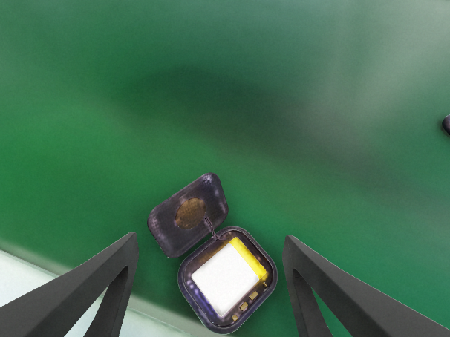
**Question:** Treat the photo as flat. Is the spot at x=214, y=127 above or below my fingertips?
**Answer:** above

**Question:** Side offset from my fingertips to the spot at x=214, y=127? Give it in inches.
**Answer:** right 0.1 inches

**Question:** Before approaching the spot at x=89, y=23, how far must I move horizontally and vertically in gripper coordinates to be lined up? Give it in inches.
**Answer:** left 4.9 inches, up 4.3 inches

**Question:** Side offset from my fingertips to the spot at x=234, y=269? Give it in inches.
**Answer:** right 0.5 inches

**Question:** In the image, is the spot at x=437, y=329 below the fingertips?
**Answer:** yes

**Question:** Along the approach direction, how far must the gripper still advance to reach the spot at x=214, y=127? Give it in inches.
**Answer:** 3.9 inches

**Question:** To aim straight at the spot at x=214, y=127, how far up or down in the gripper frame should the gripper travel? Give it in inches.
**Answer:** up 1.1 inches

